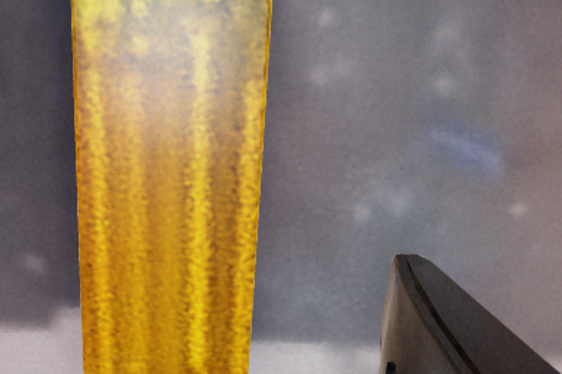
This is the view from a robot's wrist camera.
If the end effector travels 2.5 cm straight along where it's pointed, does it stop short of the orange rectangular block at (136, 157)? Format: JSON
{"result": false}
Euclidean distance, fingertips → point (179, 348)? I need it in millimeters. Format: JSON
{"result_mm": 19}
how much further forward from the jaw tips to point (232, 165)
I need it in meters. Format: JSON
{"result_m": 0.013}
